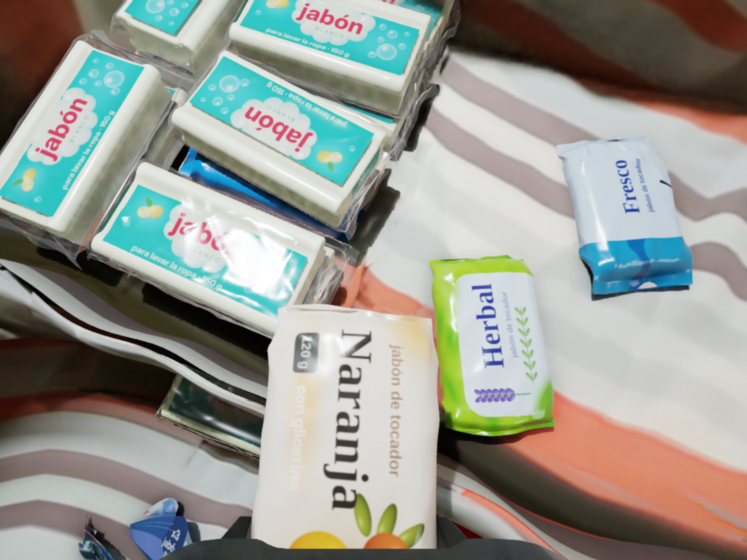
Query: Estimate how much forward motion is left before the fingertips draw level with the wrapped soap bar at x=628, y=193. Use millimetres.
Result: 142 millimetres.
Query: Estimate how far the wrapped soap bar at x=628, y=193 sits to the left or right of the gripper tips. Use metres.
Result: 0.176 metres to the right.
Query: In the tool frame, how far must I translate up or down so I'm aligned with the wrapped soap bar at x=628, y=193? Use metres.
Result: 0.105 metres up.
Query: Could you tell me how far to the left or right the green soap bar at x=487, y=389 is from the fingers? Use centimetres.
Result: 8.2 centimetres to the right.
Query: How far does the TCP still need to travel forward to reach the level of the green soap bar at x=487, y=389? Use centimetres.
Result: 9.3 centimetres.
